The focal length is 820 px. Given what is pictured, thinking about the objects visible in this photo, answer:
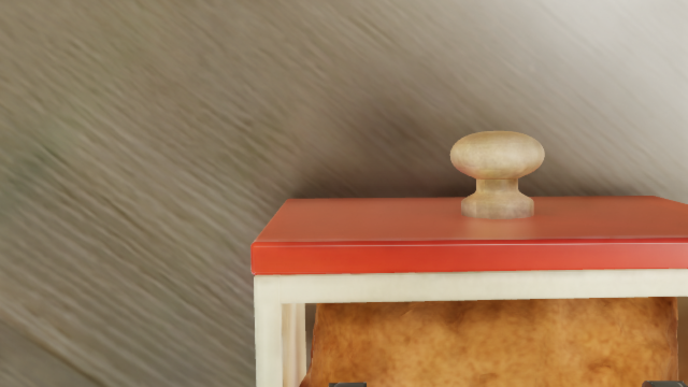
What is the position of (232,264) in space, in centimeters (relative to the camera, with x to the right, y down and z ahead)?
(-3.5, 2.2, 25.7)

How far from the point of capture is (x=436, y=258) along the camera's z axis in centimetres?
16.4

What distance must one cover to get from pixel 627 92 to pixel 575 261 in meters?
0.103

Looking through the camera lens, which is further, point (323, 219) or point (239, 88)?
point (239, 88)

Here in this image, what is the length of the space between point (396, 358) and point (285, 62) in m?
0.101

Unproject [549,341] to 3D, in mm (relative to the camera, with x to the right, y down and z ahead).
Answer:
(48, 35, 191)

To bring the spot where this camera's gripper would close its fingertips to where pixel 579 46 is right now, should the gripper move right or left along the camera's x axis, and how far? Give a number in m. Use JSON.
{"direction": "right", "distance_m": 0.040}

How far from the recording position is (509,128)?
0.820ft

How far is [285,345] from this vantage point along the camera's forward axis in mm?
173

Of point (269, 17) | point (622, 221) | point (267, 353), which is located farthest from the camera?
point (269, 17)

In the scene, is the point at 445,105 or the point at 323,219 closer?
the point at 323,219

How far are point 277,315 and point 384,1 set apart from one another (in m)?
0.117

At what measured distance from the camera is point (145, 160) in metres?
0.252

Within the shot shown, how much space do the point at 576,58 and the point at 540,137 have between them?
0.084 feet

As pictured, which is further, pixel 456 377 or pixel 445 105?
pixel 445 105

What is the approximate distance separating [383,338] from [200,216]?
8.7 cm

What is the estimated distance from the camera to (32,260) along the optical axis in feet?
0.844

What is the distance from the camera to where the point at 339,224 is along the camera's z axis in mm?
191

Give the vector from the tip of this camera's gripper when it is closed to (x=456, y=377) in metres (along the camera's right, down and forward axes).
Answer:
(-0.005, -0.003, 0.024)

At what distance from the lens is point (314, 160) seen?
25.2 centimetres

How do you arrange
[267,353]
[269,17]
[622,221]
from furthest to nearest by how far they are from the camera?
[269,17]
[622,221]
[267,353]

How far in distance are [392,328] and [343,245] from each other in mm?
37

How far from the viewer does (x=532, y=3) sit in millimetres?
244

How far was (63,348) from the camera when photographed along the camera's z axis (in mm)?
262

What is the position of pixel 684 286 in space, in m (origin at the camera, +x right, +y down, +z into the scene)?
(0.068, 0.019, 0.163)

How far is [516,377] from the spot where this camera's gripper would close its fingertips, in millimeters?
25
